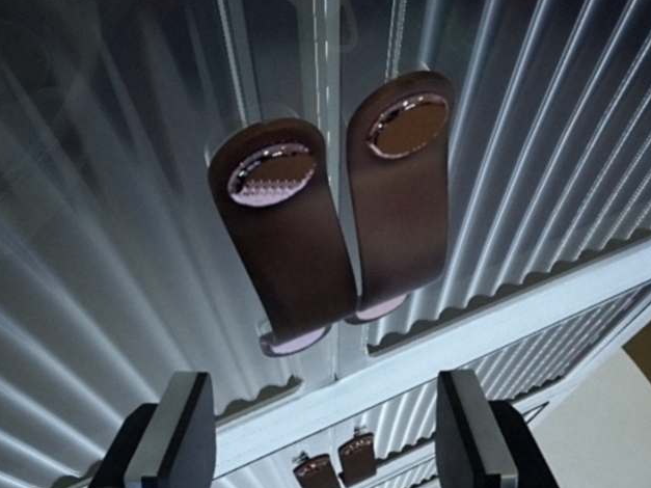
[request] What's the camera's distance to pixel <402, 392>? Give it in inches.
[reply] 11.7
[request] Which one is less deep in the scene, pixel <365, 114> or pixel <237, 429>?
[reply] pixel <365, 114>
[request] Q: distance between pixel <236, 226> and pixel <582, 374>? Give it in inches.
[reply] 18.2
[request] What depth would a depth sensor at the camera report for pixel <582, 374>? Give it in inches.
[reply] 20.3
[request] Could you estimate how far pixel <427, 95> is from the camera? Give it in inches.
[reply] 4.3
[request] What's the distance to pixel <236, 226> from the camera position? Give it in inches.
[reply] 4.7
